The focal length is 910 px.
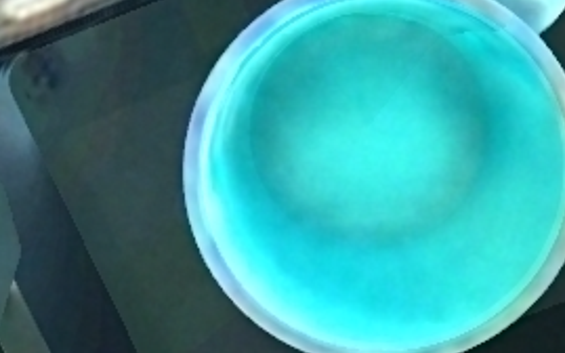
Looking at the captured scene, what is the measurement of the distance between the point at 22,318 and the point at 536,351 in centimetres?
9.4

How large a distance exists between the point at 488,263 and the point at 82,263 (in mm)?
78

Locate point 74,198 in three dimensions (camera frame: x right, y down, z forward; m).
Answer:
(-0.041, 0.004, 0.181)

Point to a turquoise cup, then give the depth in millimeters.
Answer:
(431,236), 172 millimeters

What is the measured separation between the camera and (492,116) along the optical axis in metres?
0.17

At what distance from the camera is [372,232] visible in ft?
0.58

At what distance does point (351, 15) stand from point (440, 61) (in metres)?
0.02

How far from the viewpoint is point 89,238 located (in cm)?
18.3

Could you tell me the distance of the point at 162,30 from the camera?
0.17 meters

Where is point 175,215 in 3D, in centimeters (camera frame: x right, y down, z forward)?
(-2.1, 0.8, 18.2)

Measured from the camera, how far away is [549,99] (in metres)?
0.14

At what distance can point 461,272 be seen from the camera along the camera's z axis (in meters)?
0.16

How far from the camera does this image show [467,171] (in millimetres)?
175

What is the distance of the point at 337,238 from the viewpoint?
0.580 feet

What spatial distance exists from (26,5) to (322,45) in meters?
0.06
